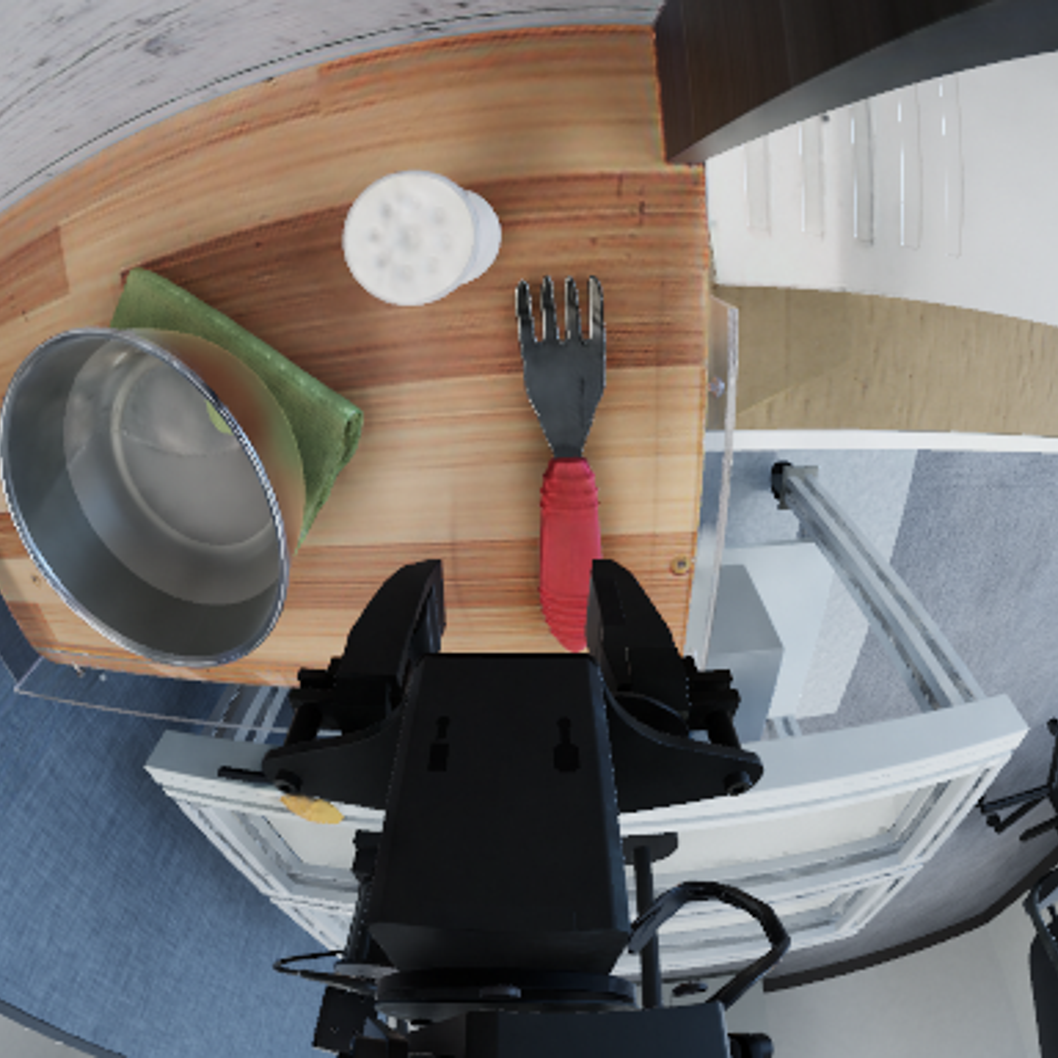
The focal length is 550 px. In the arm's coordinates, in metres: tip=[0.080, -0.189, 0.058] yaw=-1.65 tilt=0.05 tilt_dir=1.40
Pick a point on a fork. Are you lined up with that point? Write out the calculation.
Fork: pixel (557, 400)
Going straight down, the gripper lands at: (522, 517)
Gap right in the image ≈ 0.012 m
Gap up in the image ≈ 0.044 m
Image right, in the arm's axes = (cos(yaw), sin(yaw)) = (cos(-1.65), sin(-1.65)) = (-0.079, -0.997)
Image up, in the arm's axes = (-sin(yaw), cos(yaw)) = (0.997, -0.079)
Move = gap right × image right + gap up × image up = 0.012 × (-0.079, -0.997) + 0.044 × (0.997, -0.079) = (0.043, -0.015) m
Goal = tip + move = (0.080, -0.189) + (0.043, -0.015) = (0.123, -0.204) m
Distance to move = √(0.043² + (-0.015)²) = 0.046 m
Lined up (within 0.02 m)? 0.046 ≥ 0.02, so no
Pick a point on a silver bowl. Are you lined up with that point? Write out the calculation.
Silver bowl: pixel (150, 453)
Going straight down, the gripper lands at: (522, 517)
Gap right in the image ≈ -0.144 m
Gap up in the image ≈ 0.030 m
Image right, in the arm's axes = (cos(yaw), sin(yaw)) = (cos(-1.65), sin(-1.65)) = (-0.079, -0.997)
Image up, in the arm's axes = (-sin(yaw), cos(yaw)) = (0.997, -0.079)
Move = gap right × image right + gap up × image up = -0.144 × (-0.079, -0.997) + 0.030 × (0.997, -0.079) = (0.041, 0.141) m
Goal = tip + move = (0.080, -0.189) + (0.041, 0.141) = (0.121, -0.048) m
Distance to move = √(0.041² + 0.141²) = 0.147 m
Lined up (within 0.02 m)? 0.147 ≥ 0.02, so no
